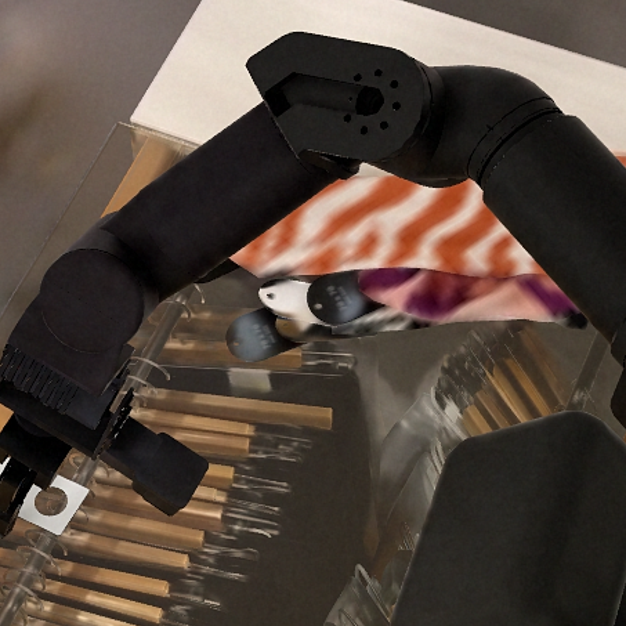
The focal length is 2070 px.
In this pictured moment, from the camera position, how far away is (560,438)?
109.3cm

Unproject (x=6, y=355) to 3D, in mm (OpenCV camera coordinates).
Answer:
(-227, 32, 1532)

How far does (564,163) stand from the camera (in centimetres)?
133.3

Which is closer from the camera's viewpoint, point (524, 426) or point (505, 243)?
point (524, 426)

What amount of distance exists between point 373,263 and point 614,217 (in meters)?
0.535

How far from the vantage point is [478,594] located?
1.051 meters

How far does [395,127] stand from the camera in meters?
1.349

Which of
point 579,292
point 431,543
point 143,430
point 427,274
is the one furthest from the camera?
point 427,274

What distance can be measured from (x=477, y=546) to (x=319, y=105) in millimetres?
411

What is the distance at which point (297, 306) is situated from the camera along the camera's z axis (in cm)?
184.6

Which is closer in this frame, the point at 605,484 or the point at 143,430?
the point at 605,484

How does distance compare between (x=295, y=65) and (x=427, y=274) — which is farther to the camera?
(x=427, y=274)

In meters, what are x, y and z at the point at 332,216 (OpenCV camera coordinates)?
(0.017, -0.087, 1.863)

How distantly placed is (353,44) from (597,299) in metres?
0.237

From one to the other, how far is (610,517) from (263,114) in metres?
0.474

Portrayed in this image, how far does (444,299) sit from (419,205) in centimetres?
9.8

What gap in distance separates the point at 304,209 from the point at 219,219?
414 millimetres

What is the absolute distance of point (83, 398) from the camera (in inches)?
60.31

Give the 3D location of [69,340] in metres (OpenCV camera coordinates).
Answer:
(-0.172, 0.020, 1.462)

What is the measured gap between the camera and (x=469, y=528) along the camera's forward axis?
3.586ft

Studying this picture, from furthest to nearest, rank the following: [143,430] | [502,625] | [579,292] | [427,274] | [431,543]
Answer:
[427,274] > [143,430] > [579,292] > [431,543] > [502,625]

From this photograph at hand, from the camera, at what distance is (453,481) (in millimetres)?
1132

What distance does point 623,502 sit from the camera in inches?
43.09
